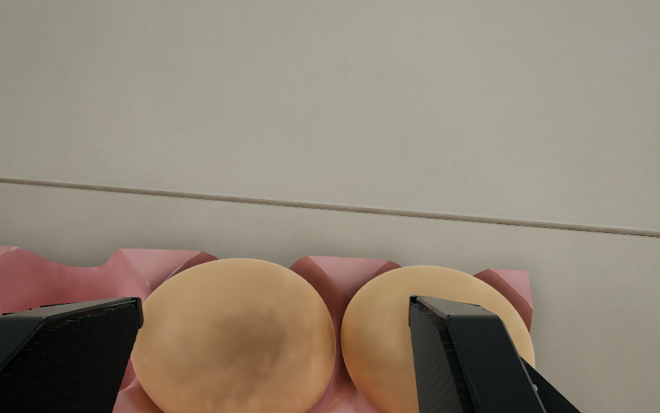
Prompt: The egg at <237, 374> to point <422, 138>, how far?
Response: 13.0 cm

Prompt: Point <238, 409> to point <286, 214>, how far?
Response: 9.3 cm

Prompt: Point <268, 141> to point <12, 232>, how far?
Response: 9.3 cm

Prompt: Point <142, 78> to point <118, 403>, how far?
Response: 15.2 cm

